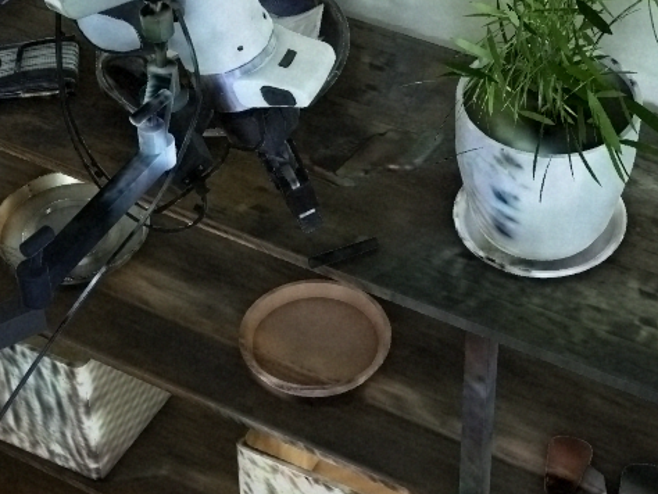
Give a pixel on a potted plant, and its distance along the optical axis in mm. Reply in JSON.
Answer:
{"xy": [557, 131], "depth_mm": 1536}

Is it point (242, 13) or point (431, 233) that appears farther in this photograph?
point (431, 233)

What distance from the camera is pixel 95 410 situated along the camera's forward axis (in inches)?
85.27

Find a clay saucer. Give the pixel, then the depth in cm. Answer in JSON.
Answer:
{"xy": [297, 351], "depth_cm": 200.1}

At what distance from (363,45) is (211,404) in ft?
1.476

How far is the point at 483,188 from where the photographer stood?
1.565m

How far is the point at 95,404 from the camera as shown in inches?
85.06

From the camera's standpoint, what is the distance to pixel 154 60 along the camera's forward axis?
141.4 cm

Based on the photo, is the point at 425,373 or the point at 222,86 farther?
the point at 425,373

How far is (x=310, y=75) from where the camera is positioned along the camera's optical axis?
4.788 feet

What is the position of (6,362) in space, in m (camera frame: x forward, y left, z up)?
(2.168, 0.417, -0.150)

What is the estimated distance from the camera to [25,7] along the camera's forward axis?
6.422 ft

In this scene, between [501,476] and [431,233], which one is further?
[501,476]

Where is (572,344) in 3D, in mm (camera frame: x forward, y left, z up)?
(1563, -223, -90)

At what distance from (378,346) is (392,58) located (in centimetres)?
35.3

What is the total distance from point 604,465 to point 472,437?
231mm

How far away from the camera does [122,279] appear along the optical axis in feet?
6.906

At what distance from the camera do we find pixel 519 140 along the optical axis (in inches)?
60.21

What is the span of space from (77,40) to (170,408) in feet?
2.134
